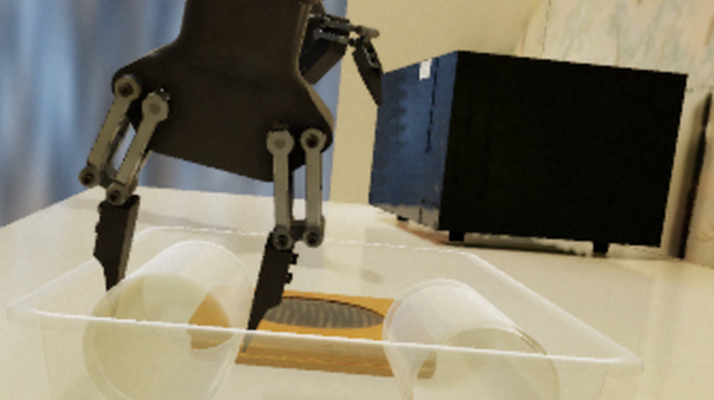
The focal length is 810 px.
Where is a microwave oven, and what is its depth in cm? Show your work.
Pixel: (433, 121)
Edges: (517, 237), (536, 57)
Apparent size = sqrt((536 - 517)**2 + (237 - 57)**2) = 181 px
Actual size ~ 26.4 cm
Depth = focal length * actual size / apparent size = 810 * 26.4 / 181 = 118.1 cm
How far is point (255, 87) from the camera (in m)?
0.327
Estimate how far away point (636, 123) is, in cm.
122.4
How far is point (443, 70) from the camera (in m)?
1.236
